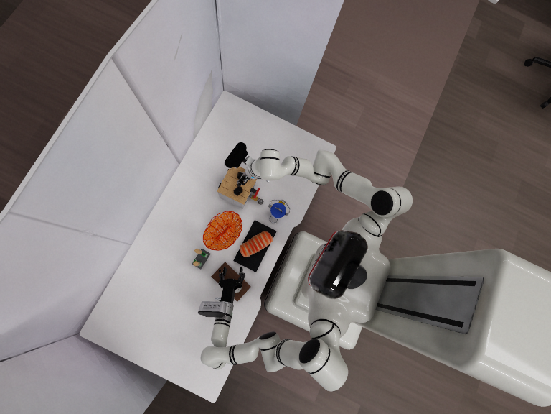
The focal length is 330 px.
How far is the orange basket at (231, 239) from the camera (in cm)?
132.8
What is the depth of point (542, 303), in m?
0.537
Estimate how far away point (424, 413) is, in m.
2.034
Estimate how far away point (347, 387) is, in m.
2.022
